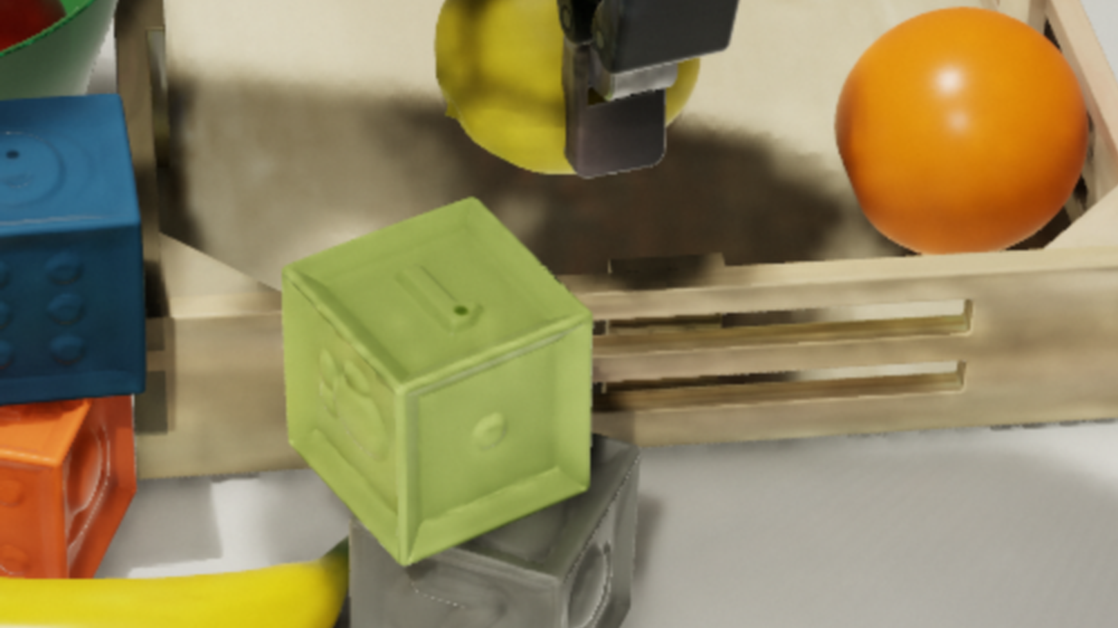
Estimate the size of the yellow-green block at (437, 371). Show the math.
Physical span ~ 7.6 cm
Endpoints: (380, 228), (499, 527)
Span in pixels = sqrt((499 - 380)**2 + (527 - 228)**2) = 322 px
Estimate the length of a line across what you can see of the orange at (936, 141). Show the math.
Physical span ~ 7.0 cm
Endpoints: (847, 177), (1079, 84)
Span in pixels = sqrt((1079 - 847)**2 + (177 - 84)**2) = 250 px
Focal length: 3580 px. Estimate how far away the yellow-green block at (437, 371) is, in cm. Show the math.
Distance from the camera = focal length * physical span / span in pixels = 3580 * 7.6 / 322 = 84.5 cm
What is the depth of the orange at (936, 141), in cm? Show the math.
Distance from the camera = focal length * physical span / span in pixels = 3580 * 7.0 / 250 = 100.2 cm
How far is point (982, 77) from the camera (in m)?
0.985
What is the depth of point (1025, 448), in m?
0.967
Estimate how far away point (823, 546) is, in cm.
92.9
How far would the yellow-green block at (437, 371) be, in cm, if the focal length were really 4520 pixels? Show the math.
Distance from the camera = focal length * physical span / span in pixels = 4520 * 7.6 / 322 = 106.7 cm
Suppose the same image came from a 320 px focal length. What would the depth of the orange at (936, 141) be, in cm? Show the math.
Distance from the camera = focal length * physical span / span in pixels = 320 * 7.0 / 250 = 9.0 cm
